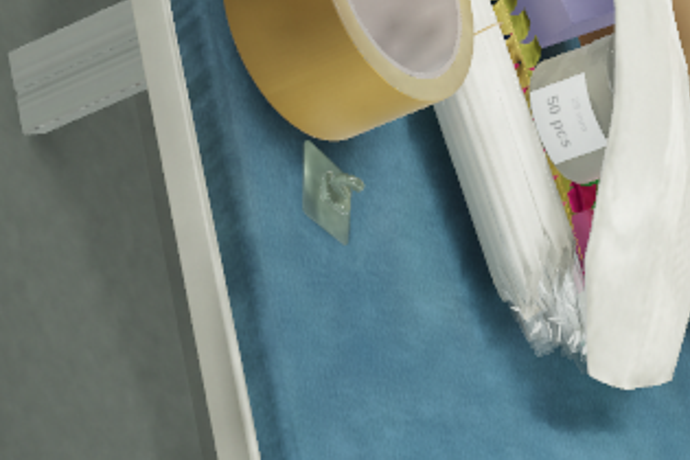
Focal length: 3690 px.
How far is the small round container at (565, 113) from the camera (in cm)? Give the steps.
Actual size ≈ 5.3 cm
Edge pixels: (555, 57), (578, 183)
Size in pixels = sqrt((578 - 555)^2 + (183 - 57)^2) = 128 px
Depth = focal length * actual size / size in pixels = 3690 * 5.3 / 128 = 152.8 cm
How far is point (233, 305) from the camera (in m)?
1.378
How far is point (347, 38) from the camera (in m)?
1.391
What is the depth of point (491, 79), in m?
1.492
